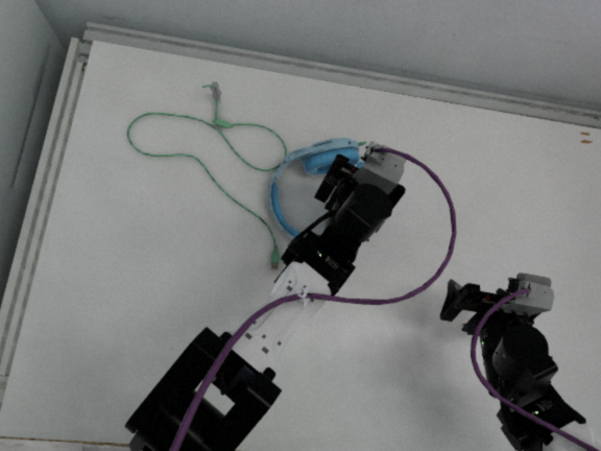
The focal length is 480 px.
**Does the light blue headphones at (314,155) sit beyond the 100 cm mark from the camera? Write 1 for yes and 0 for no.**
0

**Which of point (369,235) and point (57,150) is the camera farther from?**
point (57,150)

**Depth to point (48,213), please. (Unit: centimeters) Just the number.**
87.3

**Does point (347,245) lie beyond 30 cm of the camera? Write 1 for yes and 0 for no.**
1

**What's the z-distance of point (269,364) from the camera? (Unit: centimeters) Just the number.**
45.0

